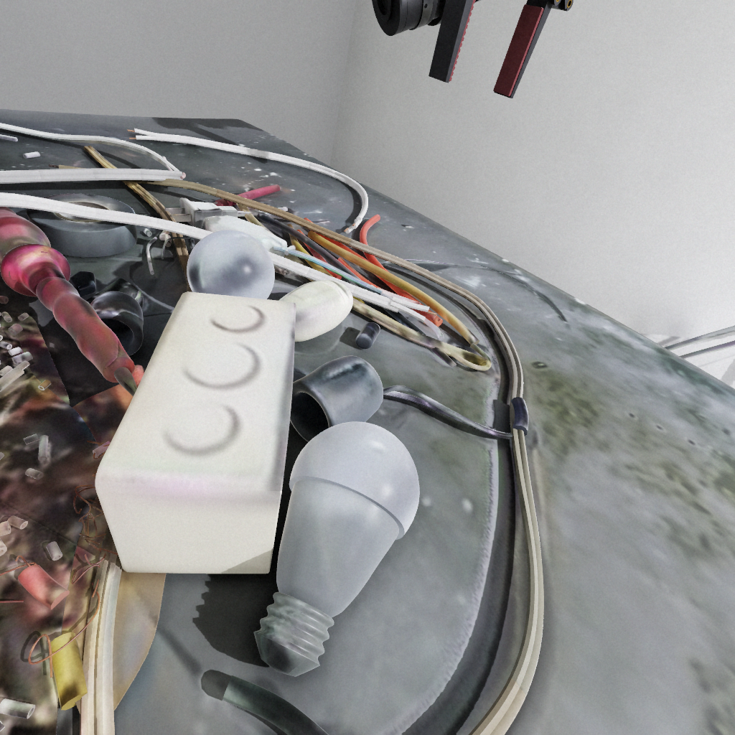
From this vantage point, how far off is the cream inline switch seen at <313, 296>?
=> 251 millimetres.
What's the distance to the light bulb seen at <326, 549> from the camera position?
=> 128 millimetres.
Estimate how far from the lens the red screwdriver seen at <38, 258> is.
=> 206 millimetres.
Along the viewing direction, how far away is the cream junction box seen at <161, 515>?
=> 117 millimetres.
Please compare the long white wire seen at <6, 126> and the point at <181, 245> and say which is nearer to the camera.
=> The point at <181, 245>.
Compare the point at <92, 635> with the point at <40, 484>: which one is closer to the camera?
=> The point at <92, 635>.
